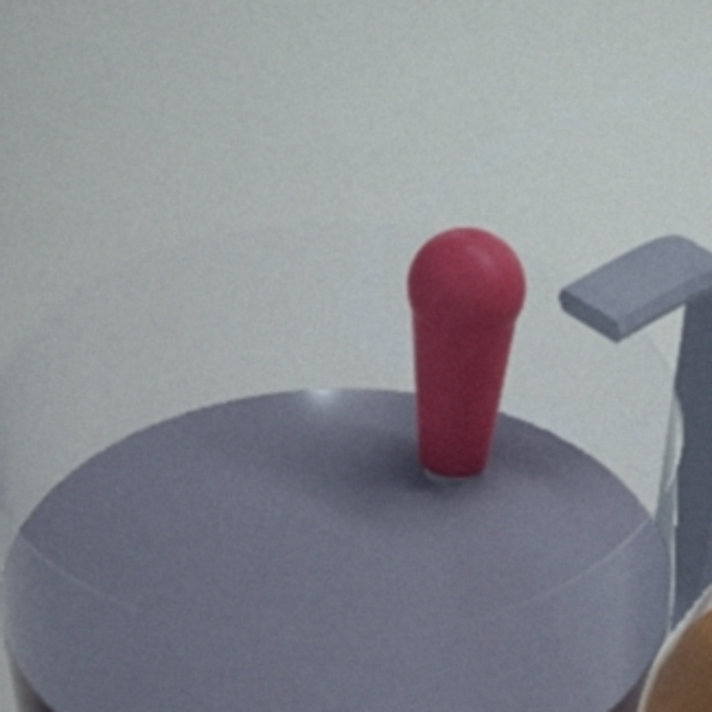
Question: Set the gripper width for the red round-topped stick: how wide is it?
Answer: Approximately 0.5 inches.

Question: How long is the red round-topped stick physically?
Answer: Approximately 1.5 inches.

